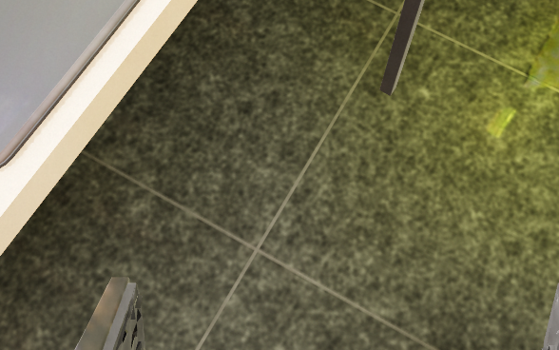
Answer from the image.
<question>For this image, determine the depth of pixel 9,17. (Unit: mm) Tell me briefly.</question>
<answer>The camera sees pixel 9,17 at a depth of 254 mm.</answer>
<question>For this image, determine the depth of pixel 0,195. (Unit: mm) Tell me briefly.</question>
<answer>The camera sees pixel 0,195 at a depth of 234 mm.</answer>
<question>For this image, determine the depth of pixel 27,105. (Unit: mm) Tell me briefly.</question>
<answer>The camera sees pixel 27,105 at a depth of 242 mm.</answer>
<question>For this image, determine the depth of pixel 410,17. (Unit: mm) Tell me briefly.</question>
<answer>The camera sees pixel 410,17 at a depth of 834 mm.</answer>
